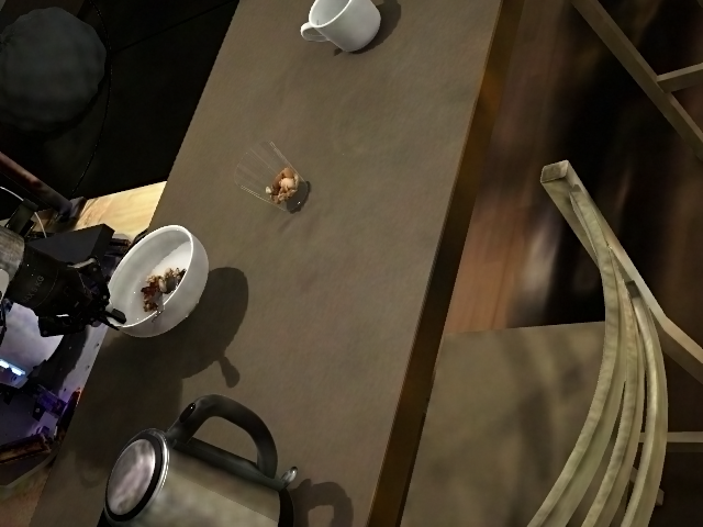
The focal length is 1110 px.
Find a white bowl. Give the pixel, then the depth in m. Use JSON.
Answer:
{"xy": [169, 243], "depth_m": 1.564}

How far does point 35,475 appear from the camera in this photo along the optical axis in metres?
1.751

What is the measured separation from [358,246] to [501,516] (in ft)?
1.279

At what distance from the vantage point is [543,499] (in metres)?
1.388

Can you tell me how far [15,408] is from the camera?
1.884 m

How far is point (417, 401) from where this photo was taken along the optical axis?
1.227 m

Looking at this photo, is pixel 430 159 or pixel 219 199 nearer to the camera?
pixel 430 159

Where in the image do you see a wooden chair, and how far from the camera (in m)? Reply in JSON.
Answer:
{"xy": [487, 461], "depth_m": 1.474}

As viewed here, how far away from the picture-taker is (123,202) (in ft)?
6.743

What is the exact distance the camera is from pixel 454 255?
1.312 meters

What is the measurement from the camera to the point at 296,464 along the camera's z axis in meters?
1.260

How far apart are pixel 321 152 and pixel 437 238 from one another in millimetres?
326

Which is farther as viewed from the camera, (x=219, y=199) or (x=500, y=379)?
(x=219, y=199)

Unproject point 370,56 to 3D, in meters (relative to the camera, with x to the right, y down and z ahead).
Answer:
(0.028, -0.300, 1.612)

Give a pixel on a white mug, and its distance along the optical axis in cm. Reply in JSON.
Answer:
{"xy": [338, 21], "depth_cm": 158.5}

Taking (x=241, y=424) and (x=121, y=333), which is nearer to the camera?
(x=241, y=424)

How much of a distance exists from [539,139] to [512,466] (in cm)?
139.2

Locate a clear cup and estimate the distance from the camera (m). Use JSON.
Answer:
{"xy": [265, 177], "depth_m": 1.475}

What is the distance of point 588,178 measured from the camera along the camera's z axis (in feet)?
8.258

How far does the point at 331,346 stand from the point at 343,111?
0.406 metres

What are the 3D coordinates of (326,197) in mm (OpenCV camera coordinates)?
(-33, -90, 1499)
